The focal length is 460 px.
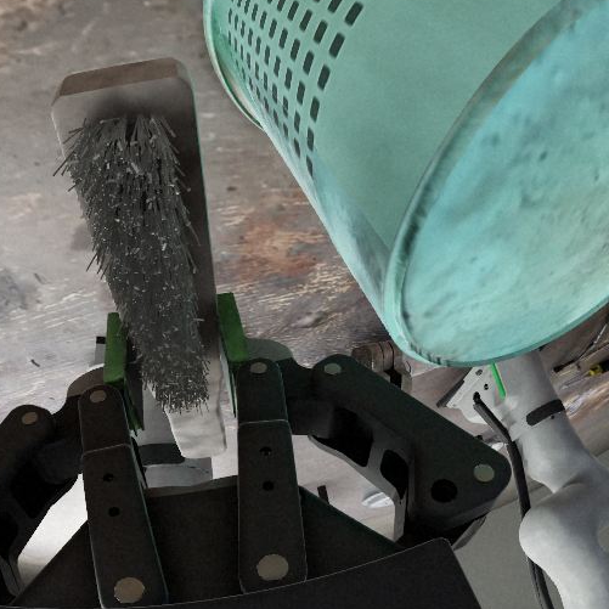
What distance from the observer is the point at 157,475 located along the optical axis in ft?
1.448

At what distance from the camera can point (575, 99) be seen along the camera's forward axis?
0.113 metres

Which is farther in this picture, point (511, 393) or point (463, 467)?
point (511, 393)

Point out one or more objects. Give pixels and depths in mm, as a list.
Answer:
- wire brush (150, 242): 91 mm
- teal plastic basket (463, 146): 112 mm

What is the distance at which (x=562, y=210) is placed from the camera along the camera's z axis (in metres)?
0.151

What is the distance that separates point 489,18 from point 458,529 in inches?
4.82

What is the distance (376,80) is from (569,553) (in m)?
0.754

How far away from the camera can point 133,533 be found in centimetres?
7.7

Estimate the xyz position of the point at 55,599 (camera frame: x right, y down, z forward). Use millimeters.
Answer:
(-41, 60, 68)

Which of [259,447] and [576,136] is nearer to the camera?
[259,447]

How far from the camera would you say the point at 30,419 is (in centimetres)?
10.1

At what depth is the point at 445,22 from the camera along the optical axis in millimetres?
111

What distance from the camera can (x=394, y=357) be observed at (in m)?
0.618

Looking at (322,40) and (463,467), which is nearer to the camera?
(463,467)

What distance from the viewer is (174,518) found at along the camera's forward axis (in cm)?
8.7

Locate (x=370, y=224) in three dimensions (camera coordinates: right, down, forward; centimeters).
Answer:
(2.2, -2.5, 14.8)

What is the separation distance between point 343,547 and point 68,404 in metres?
0.081

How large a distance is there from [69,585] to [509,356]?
222 mm
